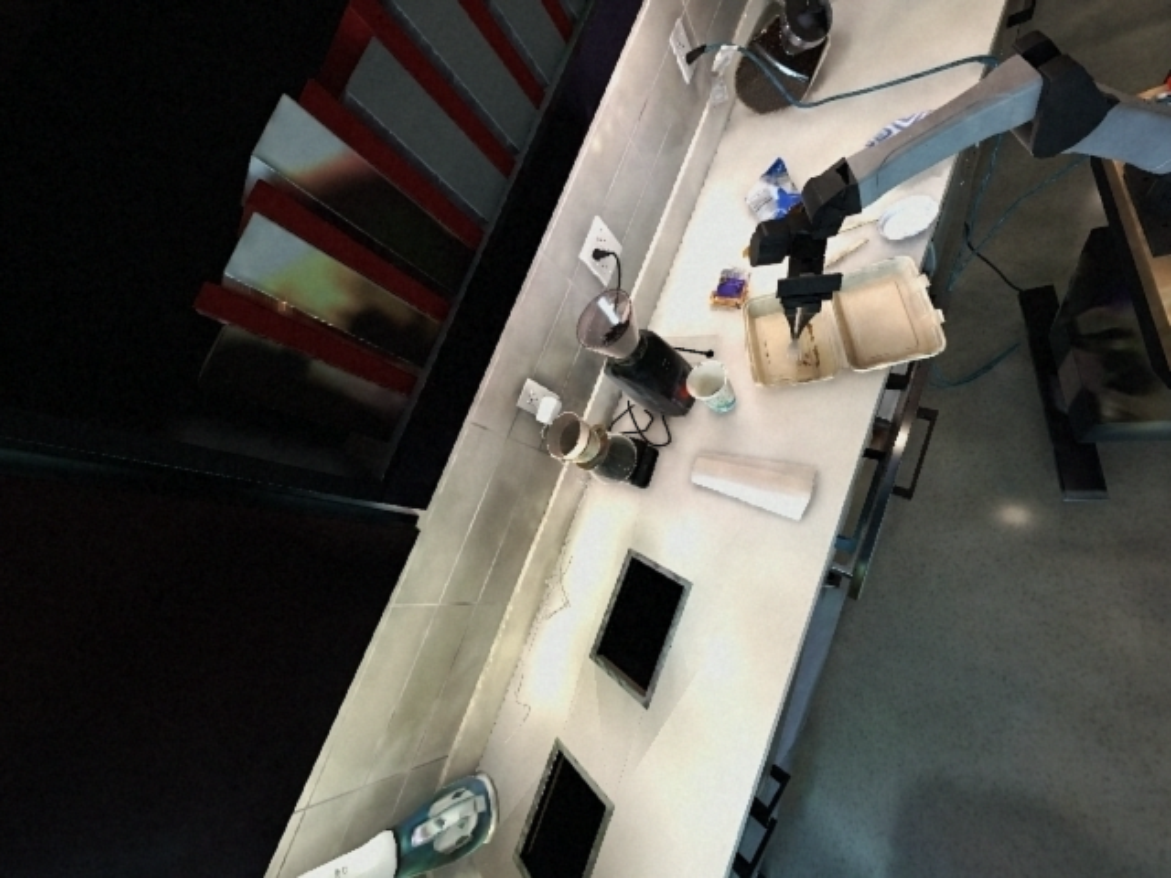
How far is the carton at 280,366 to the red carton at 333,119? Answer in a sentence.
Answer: The distance is about 20.3 centimeters.
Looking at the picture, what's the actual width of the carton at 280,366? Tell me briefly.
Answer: Maybe 5.3 centimeters.
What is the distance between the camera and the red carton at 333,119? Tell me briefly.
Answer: Depth: 29.0 centimeters.
